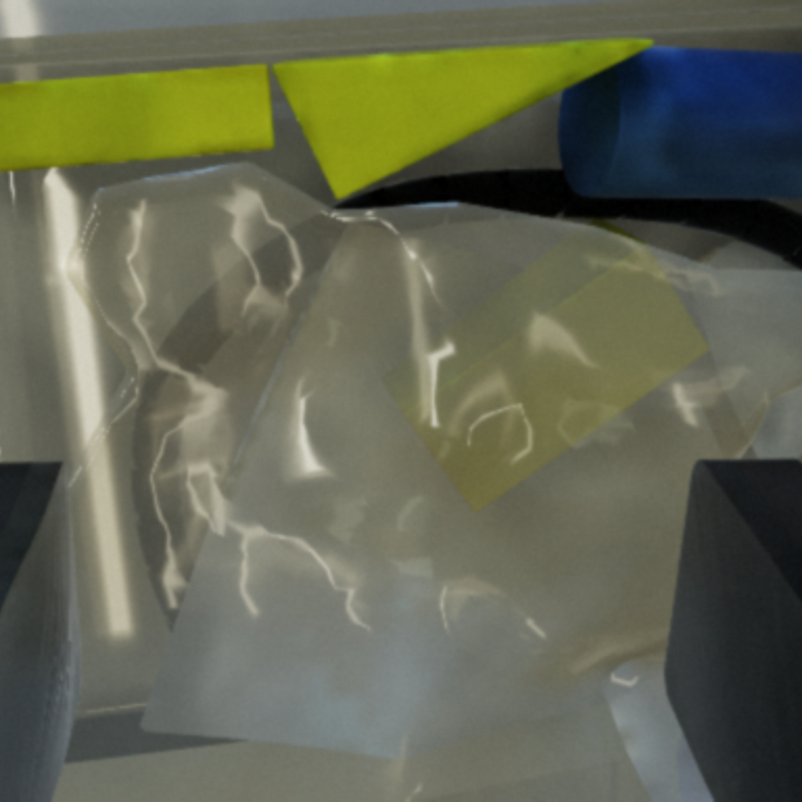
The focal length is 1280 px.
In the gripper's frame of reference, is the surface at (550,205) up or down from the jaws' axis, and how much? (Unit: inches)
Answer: 0.5 inches down
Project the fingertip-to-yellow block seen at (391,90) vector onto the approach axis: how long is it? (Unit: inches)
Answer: 5.2 inches
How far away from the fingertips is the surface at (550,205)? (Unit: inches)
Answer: 6.7 inches
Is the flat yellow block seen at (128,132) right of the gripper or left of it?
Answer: Left
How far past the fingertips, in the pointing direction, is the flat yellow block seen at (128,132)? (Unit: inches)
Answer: 4.9 inches
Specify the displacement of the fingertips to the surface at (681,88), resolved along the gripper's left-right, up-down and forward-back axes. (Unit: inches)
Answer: 2.5 inches to the right / 0.5 inches up / 5.8 inches forward
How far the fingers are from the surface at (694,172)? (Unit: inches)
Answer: 6.3 inches
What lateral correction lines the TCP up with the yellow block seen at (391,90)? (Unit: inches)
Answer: 0.4 inches to the right
